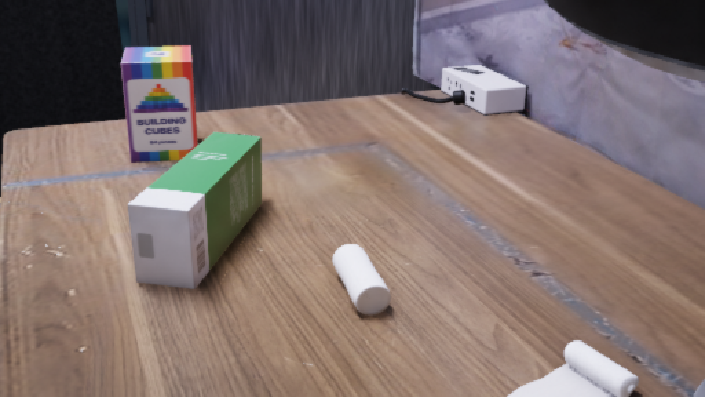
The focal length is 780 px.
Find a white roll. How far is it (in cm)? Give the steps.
Location: (346, 261)
Endpoints: (346, 287), (375, 270)
Span in pixels = sqrt((375 - 346)^2 + (287 - 270)^2) = 34 px
Real span ≈ 2.9 cm
Distance from the camera = focal length * real span / span in pixels = 780 * 2.9 / 34 = 66.5 cm
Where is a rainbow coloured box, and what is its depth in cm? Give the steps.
Location: (170, 90)
Endpoints: (155, 46), (163, 161)
Span in pixels = sqrt((163 - 155)^2 + (161 - 46)^2) = 115 px
Real span ≈ 14.5 cm
Distance from the camera = focal length * real span / span in pixels = 780 * 14.5 / 115 = 98.3 cm
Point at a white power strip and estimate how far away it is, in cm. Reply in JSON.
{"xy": [478, 88], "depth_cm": 117.4}
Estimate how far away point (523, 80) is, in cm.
119.8
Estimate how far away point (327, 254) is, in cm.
75.1
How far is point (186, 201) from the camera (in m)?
0.668
